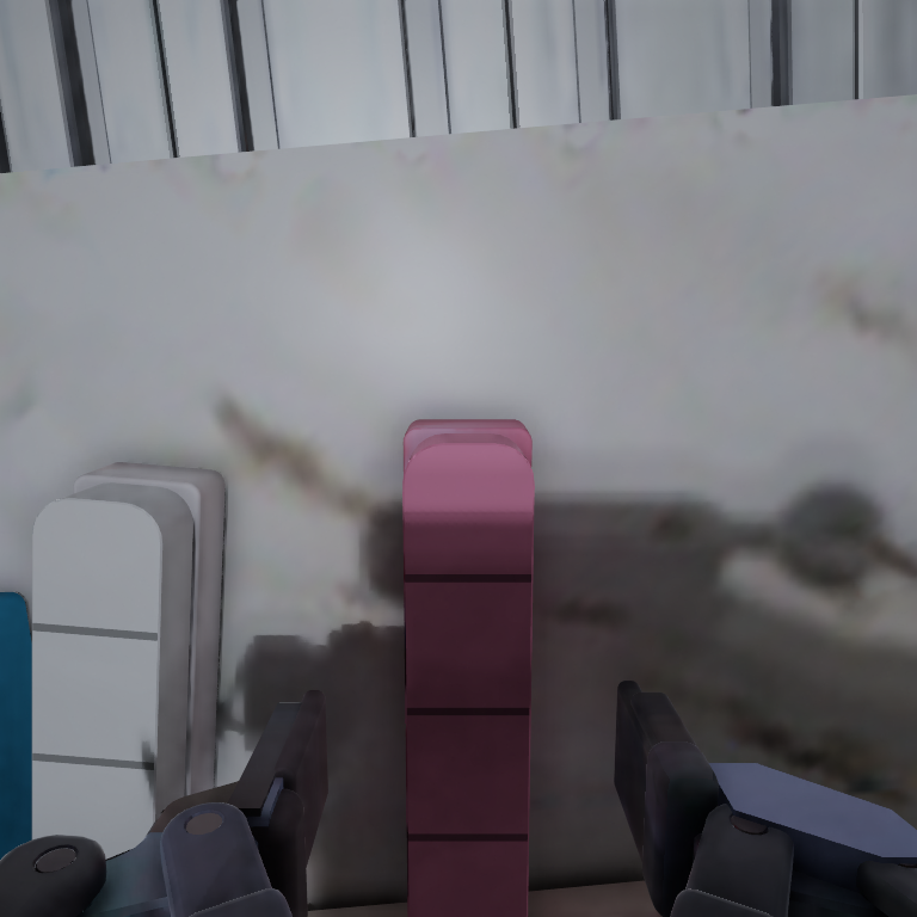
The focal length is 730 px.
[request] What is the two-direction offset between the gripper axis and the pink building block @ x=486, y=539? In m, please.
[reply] right by 0.004 m and up by 0.039 m
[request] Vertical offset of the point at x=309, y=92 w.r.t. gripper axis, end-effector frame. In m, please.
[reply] up by 0.146 m
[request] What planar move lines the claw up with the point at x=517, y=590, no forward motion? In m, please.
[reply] right by 0.011 m and up by 0.027 m
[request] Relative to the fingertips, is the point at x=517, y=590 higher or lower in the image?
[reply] higher
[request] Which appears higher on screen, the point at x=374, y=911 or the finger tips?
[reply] the finger tips
